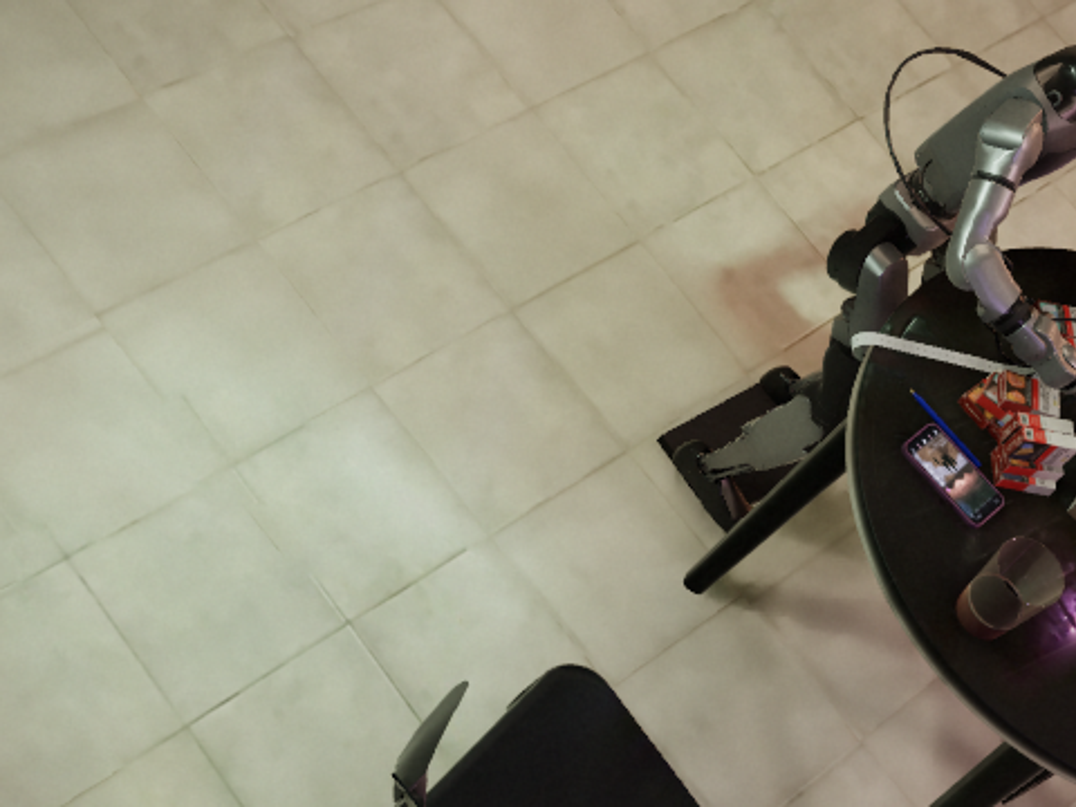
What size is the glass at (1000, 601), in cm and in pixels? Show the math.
True size ≈ 16.3 cm
Opposite edges: (968, 634), (1051, 551)
Size in the image = √((1051 − 968)² + (634 − 551)²) = 117 px
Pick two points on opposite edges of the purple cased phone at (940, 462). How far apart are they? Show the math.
True size ≈ 16.1 cm
Opposite edges: (914, 433), (990, 516)
Size in the image = √((990 − 914)² + (516 − 433)²) = 113 px
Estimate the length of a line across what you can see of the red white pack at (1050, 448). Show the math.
True size ≈ 9.9 cm
Opposite edges: (1008, 441), (1075, 453)
Size in the image = √((1075 − 1008)² + (453 − 441)²) = 68 px
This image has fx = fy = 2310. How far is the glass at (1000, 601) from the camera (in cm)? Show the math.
Depth = focal length × true size ÷ size in the image = 2310 × 16.3 ÷ 117 = 321.8 cm
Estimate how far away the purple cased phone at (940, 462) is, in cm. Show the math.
Depth = focal length × true size ÷ size in the image = 2310 × 16.1 ÷ 113 = 329.1 cm
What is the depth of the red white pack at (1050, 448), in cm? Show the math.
Depth = focal length × true size ÷ size in the image = 2310 × 9.9 ÷ 68 = 336.3 cm
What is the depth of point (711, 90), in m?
4.55
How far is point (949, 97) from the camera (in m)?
4.83
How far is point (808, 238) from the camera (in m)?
4.47
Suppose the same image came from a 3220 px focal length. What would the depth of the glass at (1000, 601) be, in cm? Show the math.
Depth = focal length × true size ÷ size in the image = 3220 × 16.3 ÷ 117 = 448.6 cm
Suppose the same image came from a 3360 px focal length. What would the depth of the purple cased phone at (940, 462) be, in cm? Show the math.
Depth = focal length × true size ÷ size in the image = 3360 × 16.1 ÷ 113 = 478.7 cm
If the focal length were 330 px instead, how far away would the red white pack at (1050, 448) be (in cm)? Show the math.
Depth = focal length × true size ÷ size in the image = 330 × 9.9 ÷ 68 = 48.0 cm
